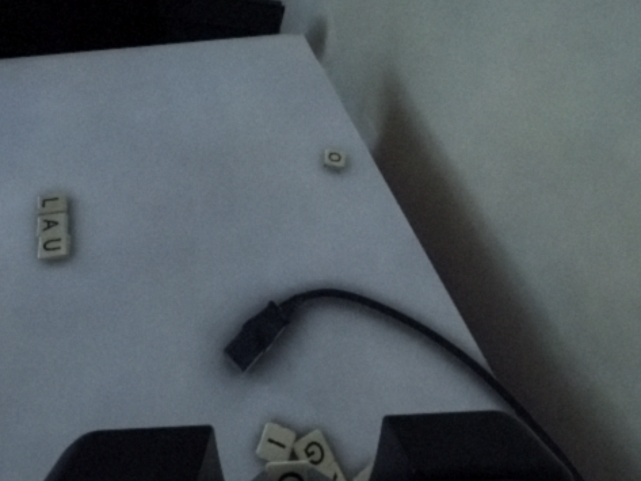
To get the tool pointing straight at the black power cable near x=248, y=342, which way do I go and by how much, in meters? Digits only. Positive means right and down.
(-0.020, -0.018)

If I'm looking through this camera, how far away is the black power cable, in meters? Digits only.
0.207

